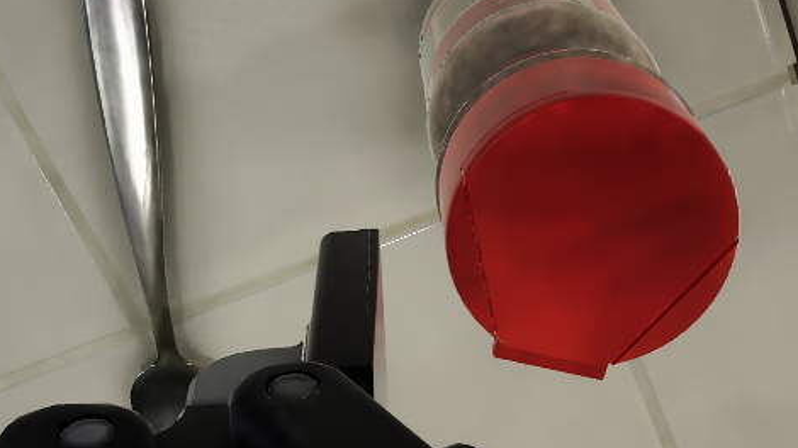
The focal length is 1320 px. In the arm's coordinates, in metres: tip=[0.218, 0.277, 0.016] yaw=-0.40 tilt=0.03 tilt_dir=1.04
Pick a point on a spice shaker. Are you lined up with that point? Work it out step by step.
Spice shaker: at (554, 119)
Spot straight below the gripper: (615, 207)
Error right in the picture: about -0.009 m
Error up in the picture: about 0.014 m
Picture right, in the arm's axes = (cos(yaw), sin(yaw)) = (cos(-0.40), sin(-0.40)) = (0.921, -0.389)
Picture up, in the arm's axes = (-sin(yaw), cos(yaw)) = (0.389, 0.921)
Move = error right * picture right + error up * picture up = -0.009 * (0.921, -0.389) + 0.014 * (0.389, 0.921) = (-0.003, 0.016) m
New position = tip + move = (0.218, 0.277) + (-0.003, 0.016) = (0.215, 0.293) m
Distance to move = sqrt((-0.003)^2 + 0.016^2) = 0.016 m
Lined up (within 0.02 m)? 0.016 < 0.02, so yes
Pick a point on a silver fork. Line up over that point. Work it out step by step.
Silver fork: at (129, 112)
Spot straight below the gripper: (615, 207)
Error right in the picture: about -0.091 m
Error up in the picture: about -0.013 m (measured parallel to the ground, though from here the point appears above the landing spot)
Picture right, in the arm's axes = (cos(yaw), sin(yaw)) = (cos(-0.40), sin(-0.40)) = (0.921, -0.389)
Picture up, in the arm's axes = (-sin(yaw), cos(yaw)) = (0.389, 0.921)
Move = error right * picture right + error up * picture up = -0.091 * (0.921, -0.389) + (-0.013) * (0.389, 0.921) = (-0.089, 0.023) m
New position = tip + move = (0.218, 0.277) + (-0.089, 0.023) = (0.129, 0.300) m
Distance to move = sqrt((-0.089)^2 + 0.023^2) = 0.092 m
Lined up to begin with (within 0.02 m)? 0.092 >= 0.02, so no
